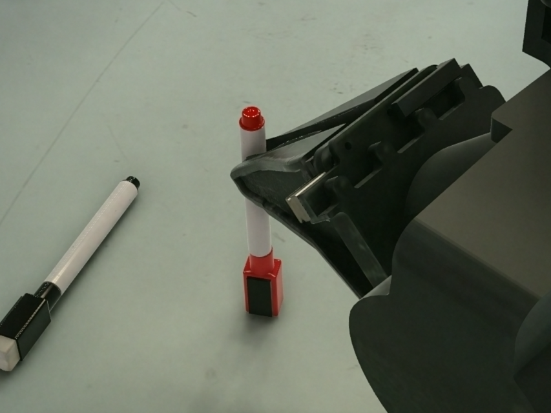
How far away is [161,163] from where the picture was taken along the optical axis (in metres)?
0.628

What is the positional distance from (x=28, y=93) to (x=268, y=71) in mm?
116

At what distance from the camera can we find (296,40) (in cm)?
68.8

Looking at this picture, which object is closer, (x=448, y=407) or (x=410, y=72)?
(x=448, y=407)

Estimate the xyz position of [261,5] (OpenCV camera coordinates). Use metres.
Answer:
(-0.007, -0.103, 0.710)

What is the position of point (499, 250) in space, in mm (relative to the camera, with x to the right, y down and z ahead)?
(48, 9, 296)

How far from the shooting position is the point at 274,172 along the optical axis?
48.5 cm

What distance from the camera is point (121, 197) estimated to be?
601 millimetres

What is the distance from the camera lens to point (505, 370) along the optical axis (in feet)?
0.973

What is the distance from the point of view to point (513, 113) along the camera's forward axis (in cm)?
32.5

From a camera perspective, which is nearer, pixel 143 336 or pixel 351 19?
pixel 143 336

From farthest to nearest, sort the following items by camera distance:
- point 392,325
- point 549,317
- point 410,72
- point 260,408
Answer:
point 260,408
point 410,72
point 392,325
point 549,317

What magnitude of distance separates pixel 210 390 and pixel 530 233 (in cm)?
25.9

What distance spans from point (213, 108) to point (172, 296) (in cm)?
11.9

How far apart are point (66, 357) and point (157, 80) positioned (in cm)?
17.2

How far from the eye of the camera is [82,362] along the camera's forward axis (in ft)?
1.798

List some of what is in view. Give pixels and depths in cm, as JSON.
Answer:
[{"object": "red pen cap", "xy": [269, 272], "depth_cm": 54.6}, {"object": "black pen cap", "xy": [17, 332], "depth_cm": 54.2}, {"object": "white pen", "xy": [105, 211], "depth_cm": 59.4}]

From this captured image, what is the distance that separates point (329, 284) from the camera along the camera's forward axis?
0.572m
